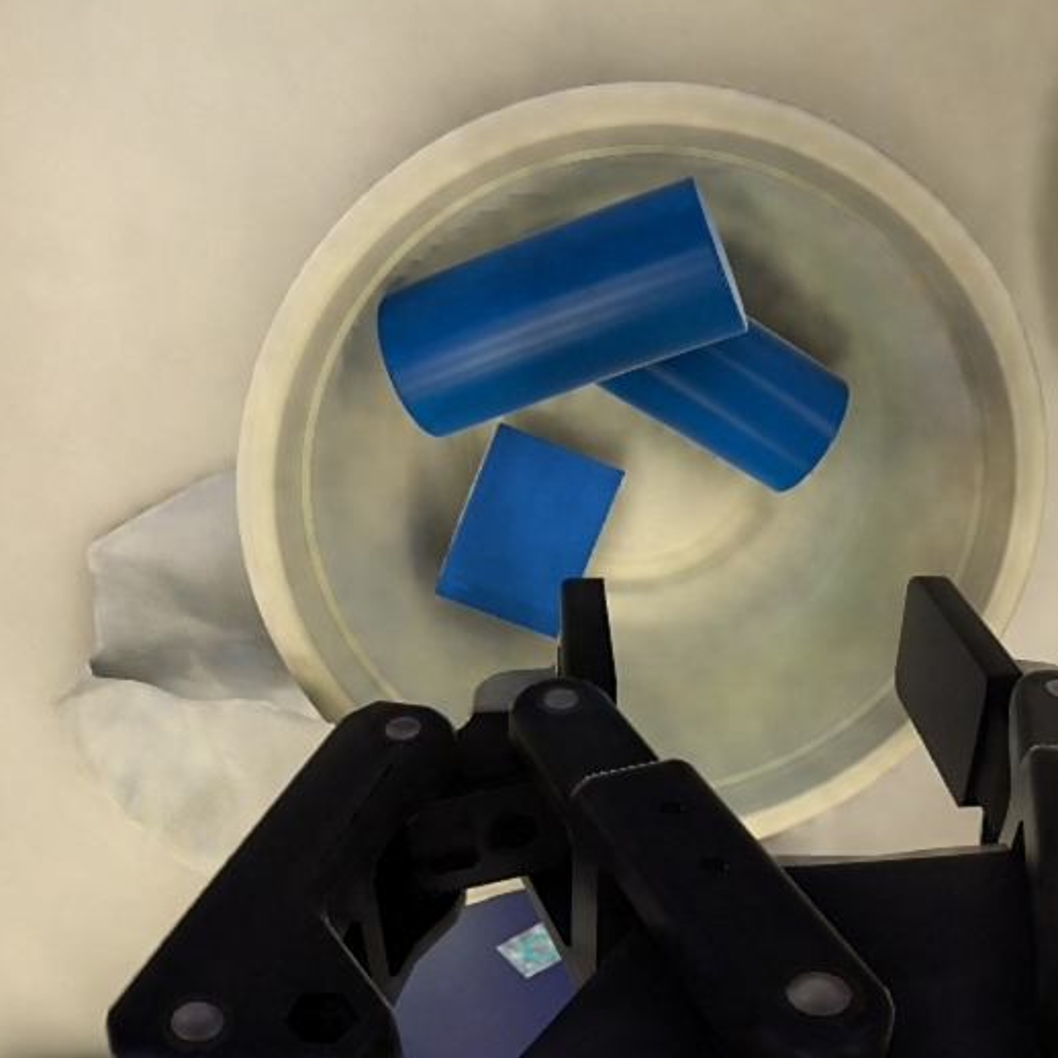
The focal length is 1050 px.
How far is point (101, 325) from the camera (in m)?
0.227
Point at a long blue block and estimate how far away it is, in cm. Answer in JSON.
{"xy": [597, 282], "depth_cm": 16.7}
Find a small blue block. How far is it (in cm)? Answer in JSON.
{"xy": [525, 519], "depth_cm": 22.8}
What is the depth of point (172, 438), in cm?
24.0
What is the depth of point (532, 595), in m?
0.232
